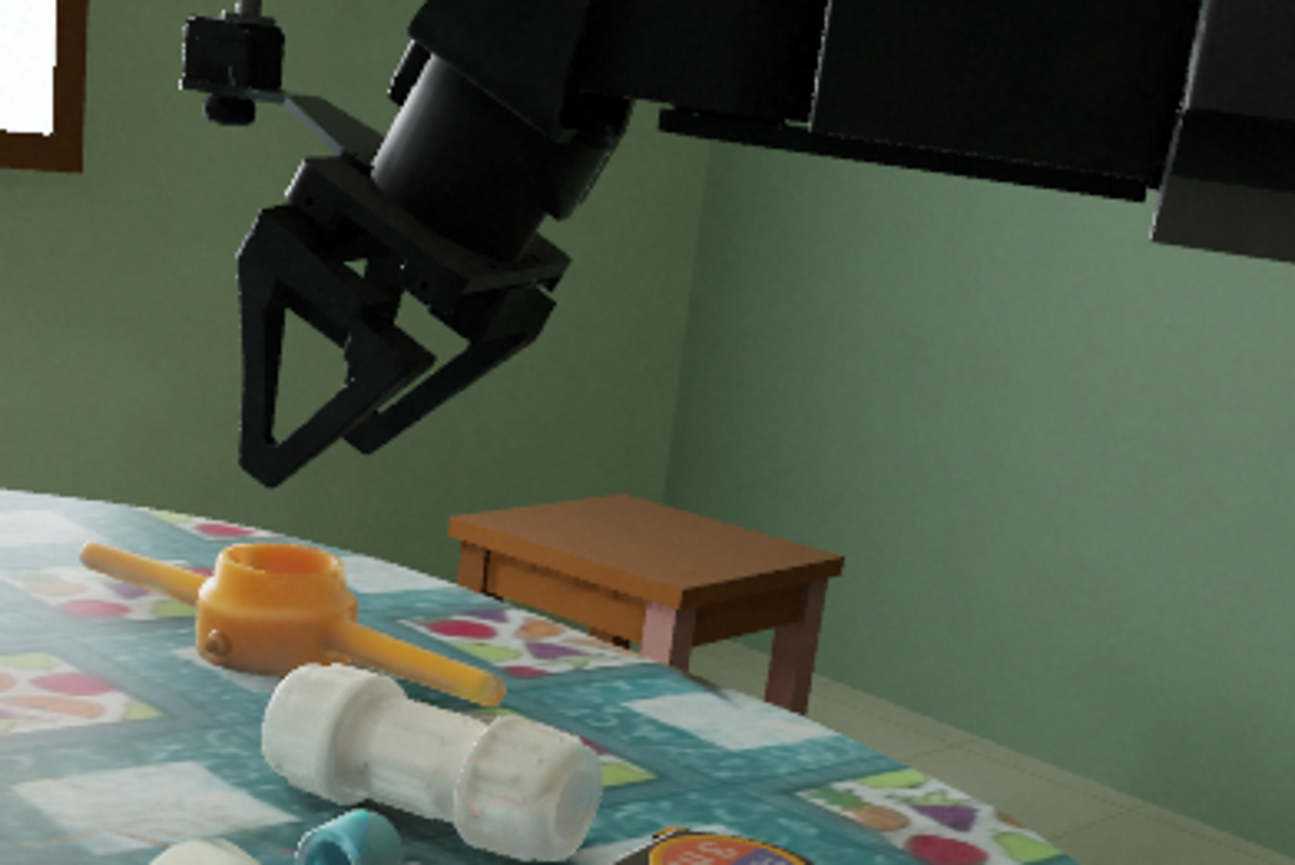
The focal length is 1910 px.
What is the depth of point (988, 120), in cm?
54.7
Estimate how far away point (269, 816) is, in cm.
56.2
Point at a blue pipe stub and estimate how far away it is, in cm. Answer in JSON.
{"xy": [329, 860], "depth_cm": 51.8}
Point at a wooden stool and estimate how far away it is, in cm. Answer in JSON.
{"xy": [707, 575], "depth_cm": 225.6}
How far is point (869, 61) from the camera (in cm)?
55.0
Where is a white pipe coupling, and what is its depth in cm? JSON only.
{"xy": [352, 720], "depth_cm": 56.1}
